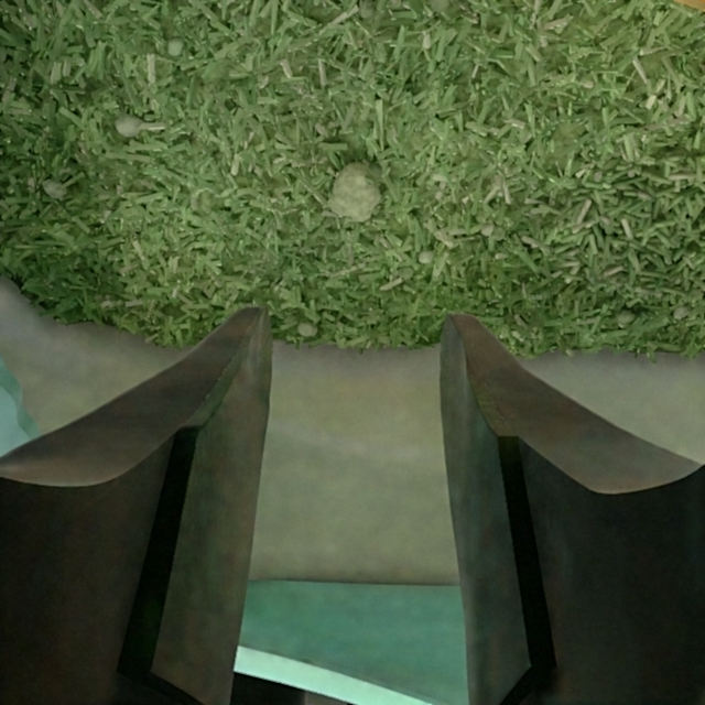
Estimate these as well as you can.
From this vantage point, how far off is the surface at 411,346? Give it in centimetres.
27.0
Depth order question: does the surface at 334,267 come after the surface at 195,399 going away from the camera?
yes
distance from camera to the surface at 126,371? Give it in centimetres.
26.0
Pick the nearer of the surface at 266,554 and the surface at 109,505.
surface at 109,505
So how far away from us is the surface at 658,219 in this picture? Give it in centimetres.
23.4
